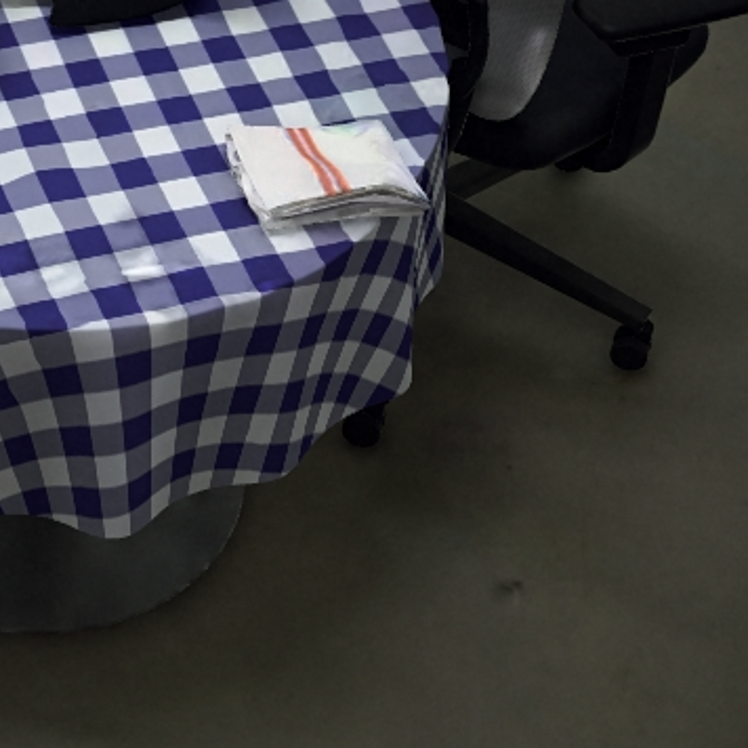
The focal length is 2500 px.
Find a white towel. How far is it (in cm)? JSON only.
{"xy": [381, 181], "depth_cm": 261.4}
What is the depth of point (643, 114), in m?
3.155
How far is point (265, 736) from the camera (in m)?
3.081
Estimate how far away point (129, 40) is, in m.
2.839
